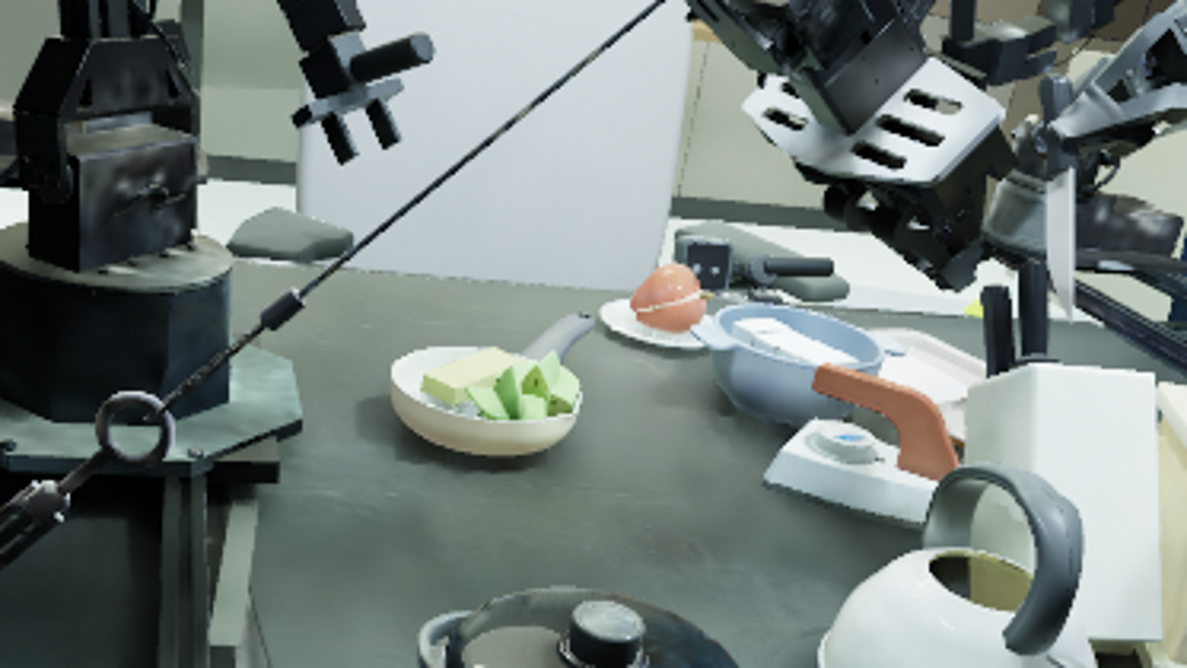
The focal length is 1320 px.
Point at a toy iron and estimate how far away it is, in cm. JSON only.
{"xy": [813, 456], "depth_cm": 79.4}
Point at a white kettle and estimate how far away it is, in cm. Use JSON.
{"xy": [953, 666], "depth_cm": 55.1}
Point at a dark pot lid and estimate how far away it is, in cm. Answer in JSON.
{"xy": [634, 666], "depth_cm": 47.5}
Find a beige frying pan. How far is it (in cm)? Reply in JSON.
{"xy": [440, 421], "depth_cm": 76.1}
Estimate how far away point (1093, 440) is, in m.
0.66
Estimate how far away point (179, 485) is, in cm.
67.2
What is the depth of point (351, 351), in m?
0.91
